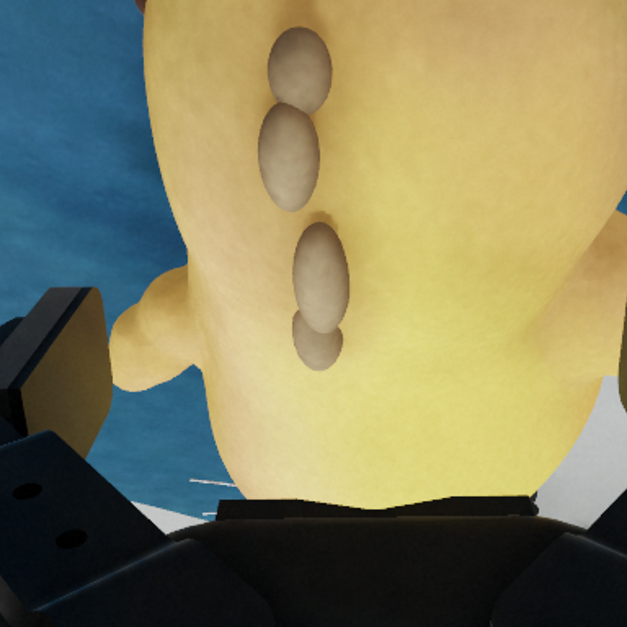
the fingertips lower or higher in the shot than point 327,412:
Higher
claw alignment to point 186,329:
Left: 4 centimetres, down: 3 centimetres
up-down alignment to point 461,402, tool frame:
Down: 3 centimetres
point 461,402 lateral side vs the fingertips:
Right
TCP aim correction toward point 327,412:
Left: 1 centimetre, down: 3 centimetres
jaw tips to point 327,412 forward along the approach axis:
3 centimetres
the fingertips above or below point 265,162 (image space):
Below
